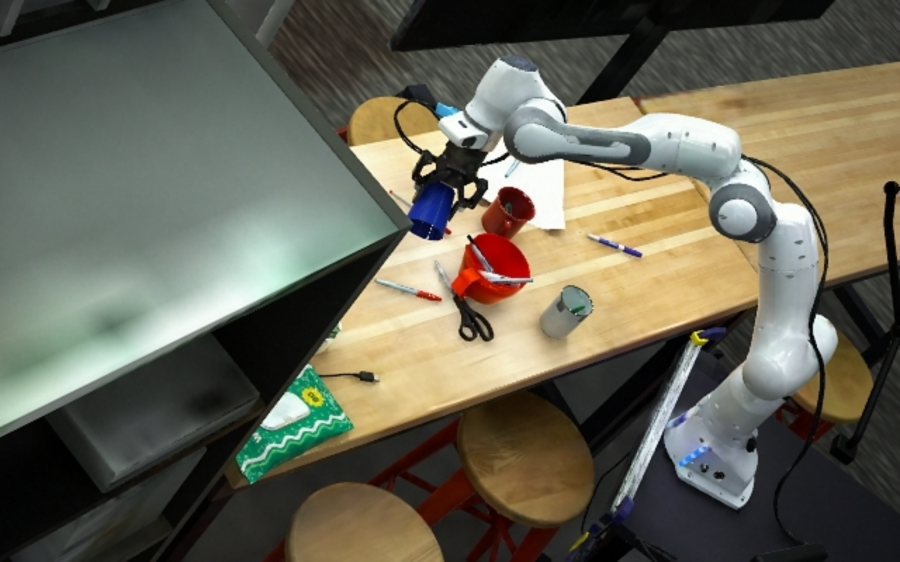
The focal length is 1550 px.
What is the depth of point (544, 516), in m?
3.234
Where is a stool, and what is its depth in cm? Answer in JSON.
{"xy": [547, 475], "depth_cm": 330.5}
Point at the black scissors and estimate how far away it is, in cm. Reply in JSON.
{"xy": [467, 319], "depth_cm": 298.5}
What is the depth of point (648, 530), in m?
2.967
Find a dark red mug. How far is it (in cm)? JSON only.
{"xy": [512, 222], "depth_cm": 313.1}
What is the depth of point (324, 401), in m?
2.680
